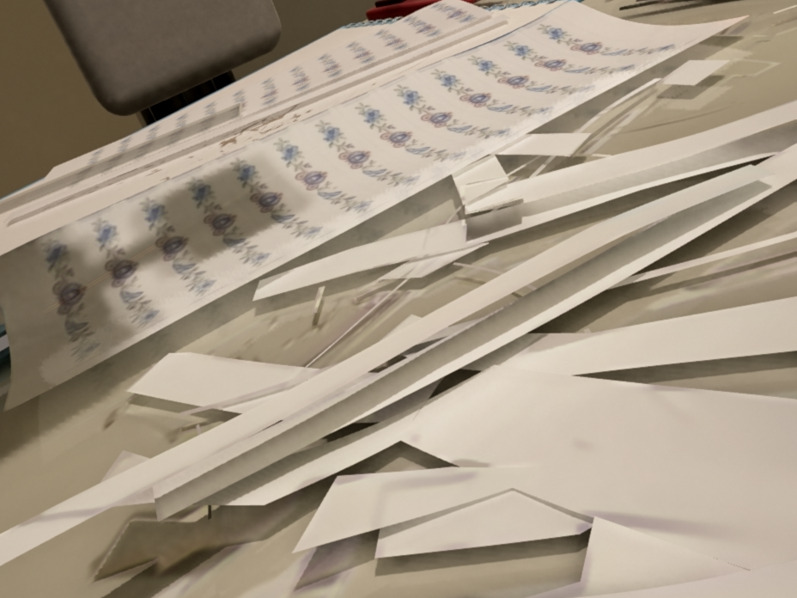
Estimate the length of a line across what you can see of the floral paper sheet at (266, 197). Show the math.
Real span: about 29.7 cm
Edges: (6, 331), (617, 18)
Apparent span = sqrt((617 - 6)^2 + (331 - 18)^2) = 687 px
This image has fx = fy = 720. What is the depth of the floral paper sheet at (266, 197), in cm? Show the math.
Distance = focal length * real span / apparent span = 720 * 29.7 / 687 = 31.1 cm
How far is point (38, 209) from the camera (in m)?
0.410
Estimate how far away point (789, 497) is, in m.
0.104
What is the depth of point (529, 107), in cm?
28.8
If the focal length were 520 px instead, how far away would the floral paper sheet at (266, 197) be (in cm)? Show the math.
Distance = focal length * real span / apparent span = 520 * 29.7 / 687 = 22.5 cm
